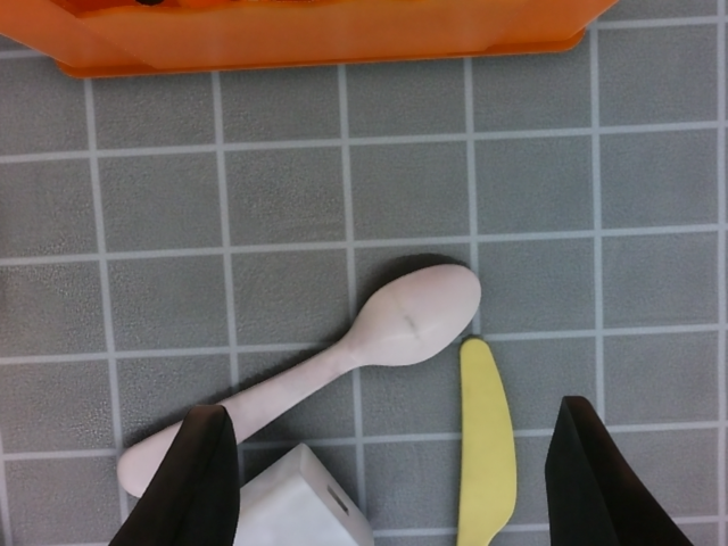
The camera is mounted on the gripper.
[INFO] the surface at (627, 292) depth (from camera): 9.9 in
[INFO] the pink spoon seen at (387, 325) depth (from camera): 9.5 in
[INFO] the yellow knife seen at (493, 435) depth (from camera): 9.9 in
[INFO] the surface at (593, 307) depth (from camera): 9.9 in
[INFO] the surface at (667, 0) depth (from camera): 9.6 in
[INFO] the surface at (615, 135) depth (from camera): 9.7 in
